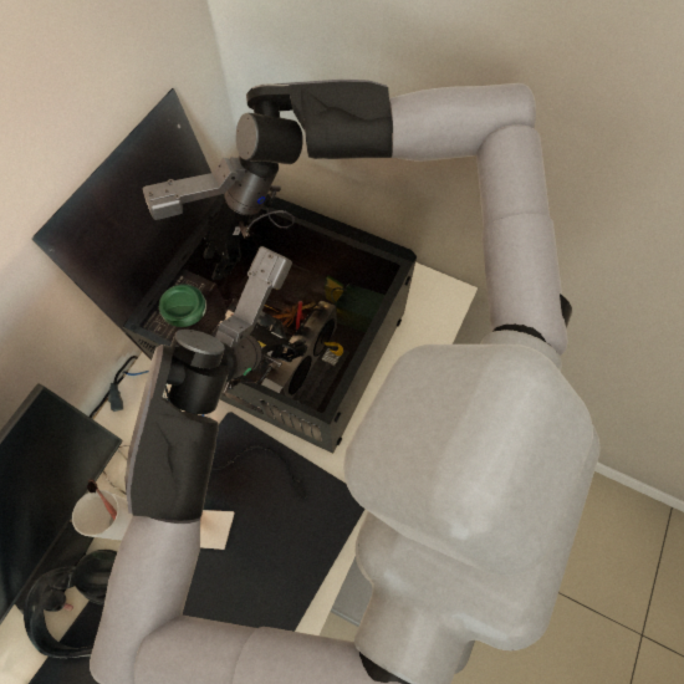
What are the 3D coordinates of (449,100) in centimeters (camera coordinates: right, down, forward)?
(13.8, -30.9, 65.2)

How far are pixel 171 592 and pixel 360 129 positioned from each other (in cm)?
60.5

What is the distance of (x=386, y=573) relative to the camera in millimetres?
471

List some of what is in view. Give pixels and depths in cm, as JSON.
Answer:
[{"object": "black headphones", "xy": [82, 572], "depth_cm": 87.7}]

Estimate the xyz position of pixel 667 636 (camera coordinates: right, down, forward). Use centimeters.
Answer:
(100.4, 90.8, 152.3)

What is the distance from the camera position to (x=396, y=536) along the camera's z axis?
473mm

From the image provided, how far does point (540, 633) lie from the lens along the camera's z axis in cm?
45.3

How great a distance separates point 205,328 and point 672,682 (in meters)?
1.701

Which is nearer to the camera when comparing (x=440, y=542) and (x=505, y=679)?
(x=440, y=542)

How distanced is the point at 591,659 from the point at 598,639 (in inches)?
2.45

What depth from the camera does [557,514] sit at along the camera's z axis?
32.6cm

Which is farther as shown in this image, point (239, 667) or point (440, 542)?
point (239, 667)

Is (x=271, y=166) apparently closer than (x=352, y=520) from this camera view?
Yes

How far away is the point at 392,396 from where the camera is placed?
38.5cm

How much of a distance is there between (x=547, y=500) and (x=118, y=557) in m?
0.471

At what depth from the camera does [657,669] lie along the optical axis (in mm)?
1486

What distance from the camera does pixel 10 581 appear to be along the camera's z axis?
81.6 centimetres

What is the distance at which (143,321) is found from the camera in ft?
2.956
